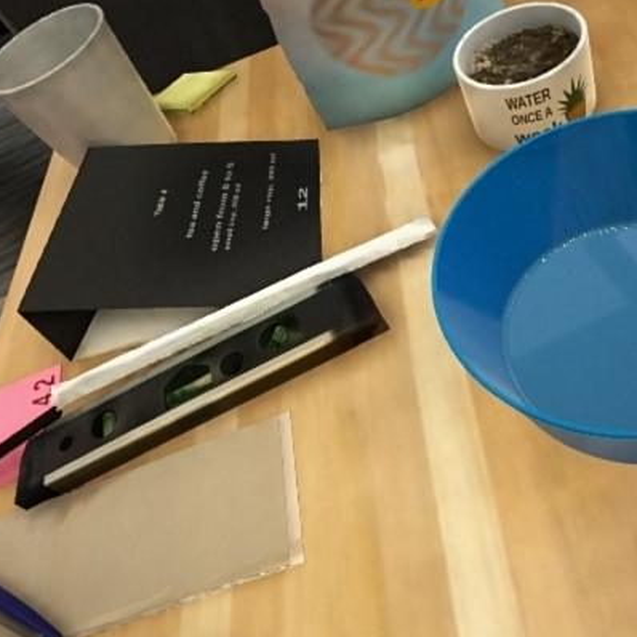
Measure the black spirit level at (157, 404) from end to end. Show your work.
Physical size ≈ 22.7 cm
Endpoints: (17, 476), (372, 297)
Size in the image = sqrt((372 - 17)^2 + (476 - 297)^2) = 398 px
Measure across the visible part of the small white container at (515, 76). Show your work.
Physical size ≈ 7.6 cm
Endpoints: (464, 95), (590, 49)
Size in the image = sqrt((590 - 464)^2 + (95 - 49)^2) = 134 px
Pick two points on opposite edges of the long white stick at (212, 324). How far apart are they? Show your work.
Physical size ≈ 24.2 cm
Endpoints: (51, 400), (431, 222)
Size in the image = sqrt((431 - 51)^2 + (400 - 222)^2) = 420 px
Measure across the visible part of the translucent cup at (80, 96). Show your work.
Physical size ≈ 8.8 cm
Endpoints: (29, 127), (134, 65)
Size in the image = sqrt((134 - 29)^2 + (127 - 65)^2) = 122 px
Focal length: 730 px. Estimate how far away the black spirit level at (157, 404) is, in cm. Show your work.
Distance = focal length * physical size / size in the image = 730 * 22.7 / 398 = 41.6 cm
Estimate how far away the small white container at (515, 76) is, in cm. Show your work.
Distance = focal length * physical size / size in the image = 730 * 7.6 / 134 = 41.4 cm
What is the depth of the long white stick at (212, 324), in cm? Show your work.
Distance = focal length * physical size / size in the image = 730 * 24.2 / 420 = 42.1 cm
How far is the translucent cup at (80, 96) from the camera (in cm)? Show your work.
Distance = focal length * physical size / size in the image = 730 * 8.8 / 122 = 52.7 cm
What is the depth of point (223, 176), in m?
0.503
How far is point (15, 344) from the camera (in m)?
0.513
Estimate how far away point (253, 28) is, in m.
0.914
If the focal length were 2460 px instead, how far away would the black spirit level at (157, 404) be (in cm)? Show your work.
Distance = focal length * physical size / size in the image = 2460 * 22.7 / 398 = 140.3 cm
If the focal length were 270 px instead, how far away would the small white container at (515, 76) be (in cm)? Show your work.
Distance = focal length * physical size / size in the image = 270 * 7.6 / 134 = 15.3 cm
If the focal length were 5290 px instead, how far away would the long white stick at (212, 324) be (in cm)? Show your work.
Distance = focal length * physical size / size in the image = 5290 * 24.2 / 420 = 304.8 cm
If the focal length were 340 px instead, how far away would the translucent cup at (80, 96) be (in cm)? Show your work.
Distance = focal length * physical size / size in the image = 340 * 8.8 / 122 = 24.5 cm
